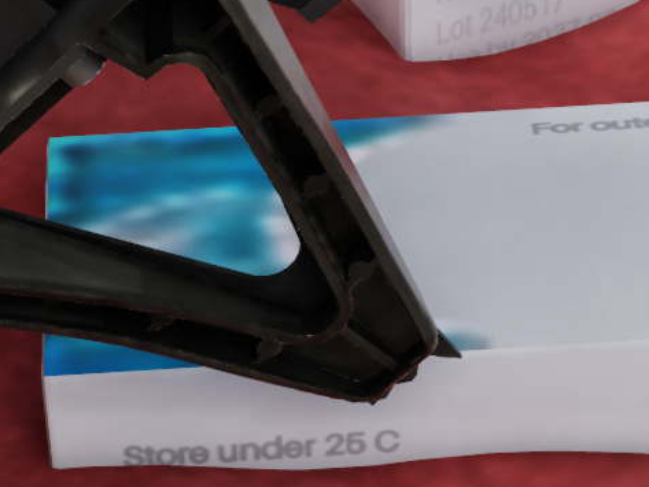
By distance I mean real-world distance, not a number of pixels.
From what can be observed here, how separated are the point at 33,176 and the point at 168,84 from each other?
0.03 metres

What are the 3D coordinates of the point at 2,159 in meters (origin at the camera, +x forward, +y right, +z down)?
(0.472, -0.049, -0.013)

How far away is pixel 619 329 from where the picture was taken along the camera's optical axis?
403 mm

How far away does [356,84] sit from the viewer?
18.99 inches

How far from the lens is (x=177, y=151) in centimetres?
44.3

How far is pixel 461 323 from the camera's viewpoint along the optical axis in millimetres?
405

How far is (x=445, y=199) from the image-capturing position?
16.95 inches

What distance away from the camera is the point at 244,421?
404mm

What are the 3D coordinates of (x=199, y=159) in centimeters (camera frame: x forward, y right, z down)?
(44.1, -1.8, -1.2)

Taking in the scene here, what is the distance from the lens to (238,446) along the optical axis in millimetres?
407

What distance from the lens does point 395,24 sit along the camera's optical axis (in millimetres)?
490

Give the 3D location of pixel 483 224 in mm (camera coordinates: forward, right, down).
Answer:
(425, 22, -3)

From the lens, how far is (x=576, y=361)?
1.320 ft
